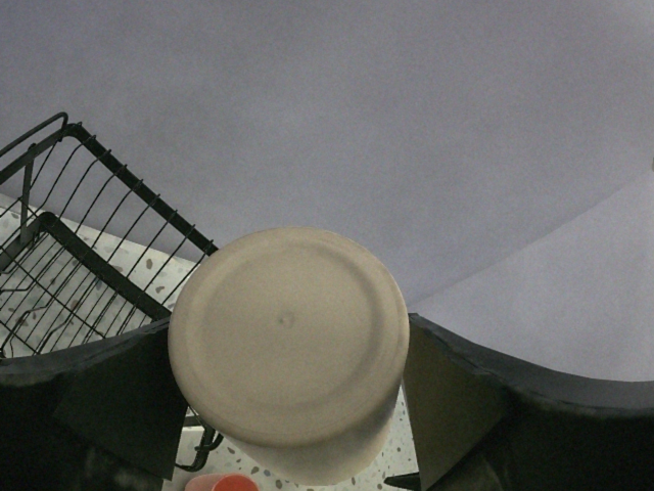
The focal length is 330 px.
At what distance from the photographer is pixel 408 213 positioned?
1.956 ft

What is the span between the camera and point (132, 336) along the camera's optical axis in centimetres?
6.9

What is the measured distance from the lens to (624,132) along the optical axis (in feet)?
1.527

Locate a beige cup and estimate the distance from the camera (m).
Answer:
(266, 378), 0.069 m

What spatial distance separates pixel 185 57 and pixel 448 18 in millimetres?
286

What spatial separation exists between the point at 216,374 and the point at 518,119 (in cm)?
53.0

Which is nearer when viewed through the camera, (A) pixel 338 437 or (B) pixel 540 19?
(A) pixel 338 437

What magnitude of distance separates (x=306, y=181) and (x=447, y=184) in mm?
244

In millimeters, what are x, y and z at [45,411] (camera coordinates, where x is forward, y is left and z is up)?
(35, 45, -27)

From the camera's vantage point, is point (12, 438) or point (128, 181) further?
point (128, 181)

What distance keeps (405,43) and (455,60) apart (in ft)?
0.236

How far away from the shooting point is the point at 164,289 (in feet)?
1.679

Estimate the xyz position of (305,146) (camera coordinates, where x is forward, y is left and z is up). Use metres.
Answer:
(0.428, 0.029, 0.131)

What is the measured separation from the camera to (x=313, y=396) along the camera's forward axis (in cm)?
6.6

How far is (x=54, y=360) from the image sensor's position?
4.5 centimetres

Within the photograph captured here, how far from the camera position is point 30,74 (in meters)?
0.233

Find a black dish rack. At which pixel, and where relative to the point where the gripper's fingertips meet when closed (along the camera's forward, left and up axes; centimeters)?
[149, 305], offset (32.7, 24.6, -6.6)

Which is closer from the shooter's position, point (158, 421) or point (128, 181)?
point (158, 421)

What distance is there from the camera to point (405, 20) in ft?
0.959
